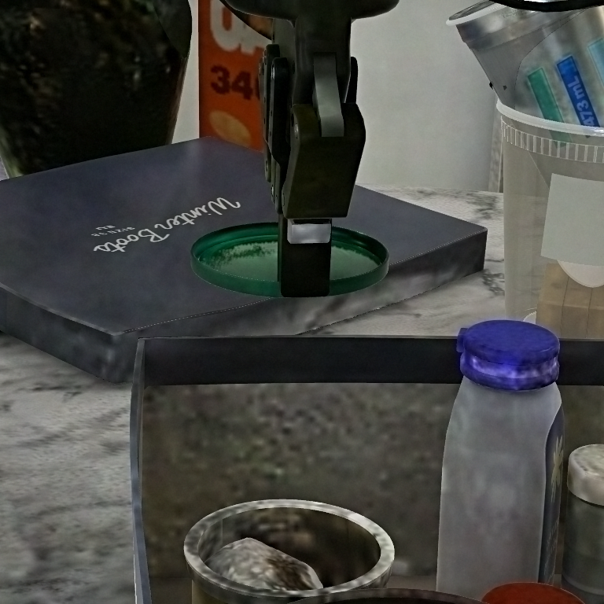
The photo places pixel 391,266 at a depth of 1186 mm.
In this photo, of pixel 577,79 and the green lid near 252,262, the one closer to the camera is the green lid near 252,262.
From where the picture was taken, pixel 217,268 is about 865 mm away.
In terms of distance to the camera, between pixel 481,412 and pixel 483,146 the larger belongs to pixel 483,146.
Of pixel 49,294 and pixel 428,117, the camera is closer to pixel 49,294.
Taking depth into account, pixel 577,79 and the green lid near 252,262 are 281 mm apart.
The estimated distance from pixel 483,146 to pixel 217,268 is 1307 mm.
